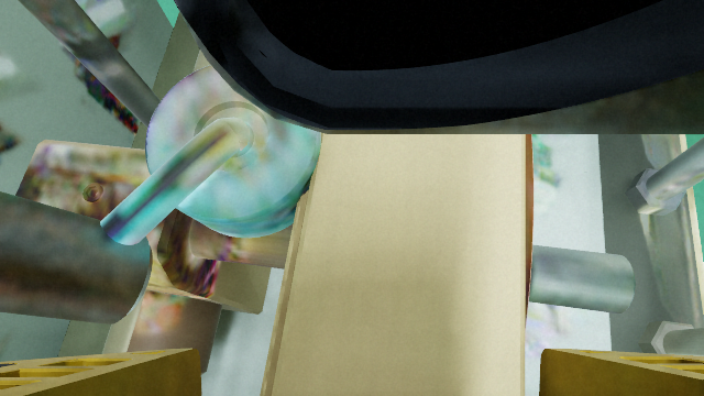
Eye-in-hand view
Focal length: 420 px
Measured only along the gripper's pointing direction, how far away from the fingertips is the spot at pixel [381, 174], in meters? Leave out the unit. 0.021
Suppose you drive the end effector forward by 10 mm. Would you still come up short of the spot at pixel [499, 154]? Yes
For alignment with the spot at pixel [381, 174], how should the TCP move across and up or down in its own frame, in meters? right: 0.003, up: 0.043
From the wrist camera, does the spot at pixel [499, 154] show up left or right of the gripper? right
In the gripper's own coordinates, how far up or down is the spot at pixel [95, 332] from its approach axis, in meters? down: 0.113
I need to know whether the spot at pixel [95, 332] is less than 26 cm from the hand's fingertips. No
